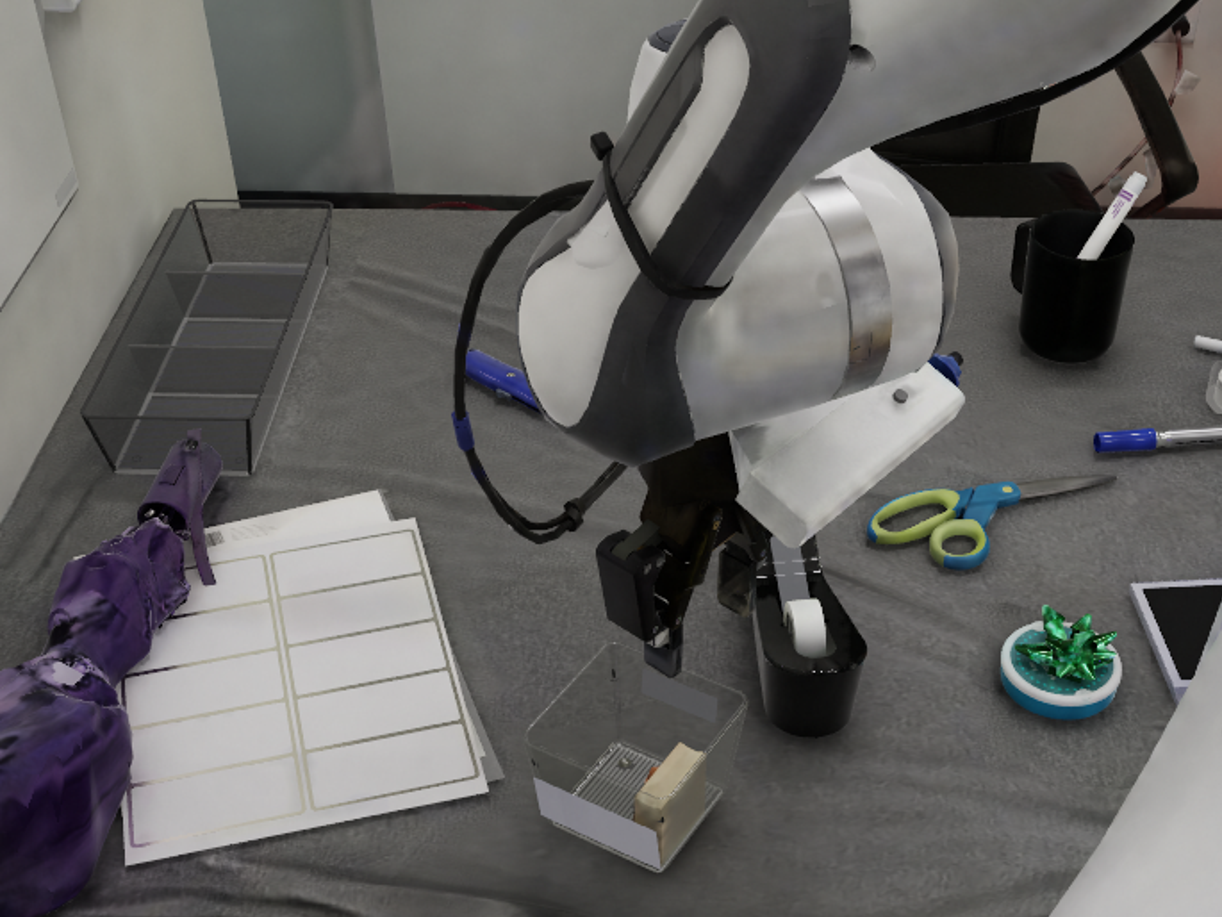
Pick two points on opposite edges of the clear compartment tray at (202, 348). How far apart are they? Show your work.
Physical size ~ 13.1 cm
Edges: (134, 305), (292, 362)
Apparent size = sqrt((292 - 134)**2 + (362 - 305)**2) = 168 px
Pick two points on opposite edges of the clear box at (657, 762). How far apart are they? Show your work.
Physical size ~ 12.2 cm
Edges: (542, 710), (724, 793)
Apparent size = sqrt((724 - 542)**2 + (793 - 710)**2) = 200 px
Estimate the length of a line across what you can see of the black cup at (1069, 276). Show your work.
Physical size ~ 12.7 cm
Edges: (1059, 363), (1078, 209)
Apparent size = sqrt((1078 - 1059)**2 + (363 - 209)**2) = 155 px
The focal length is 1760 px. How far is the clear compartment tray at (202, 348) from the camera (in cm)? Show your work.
Depth = focal length * physical size / apparent size = 1760 * 13.1 / 168 = 137.2 cm
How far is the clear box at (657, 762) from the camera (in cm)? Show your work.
Depth = focal length * physical size / apparent size = 1760 * 12.2 / 200 = 107.4 cm
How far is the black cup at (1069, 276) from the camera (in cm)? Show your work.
Depth = focal length * physical size / apparent size = 1760 * 12.7 / 155 = 144.2 cm
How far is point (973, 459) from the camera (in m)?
1.343
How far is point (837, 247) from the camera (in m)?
0.681
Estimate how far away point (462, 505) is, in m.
1.297
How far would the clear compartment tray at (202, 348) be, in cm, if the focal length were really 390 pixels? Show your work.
Depth = focal length * physical size / apparent size = 390 * 13.1 / 168 = 30.4 cm
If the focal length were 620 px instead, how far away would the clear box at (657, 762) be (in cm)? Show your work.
Depth = focal length * physical size / apparent size = 620 * 12.2 / 200 = 37.8 cm
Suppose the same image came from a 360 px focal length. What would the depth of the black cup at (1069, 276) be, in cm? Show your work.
Depth = focal length * physical size / apparent size = 360 * 12.7 / 155 = 29.5 cm
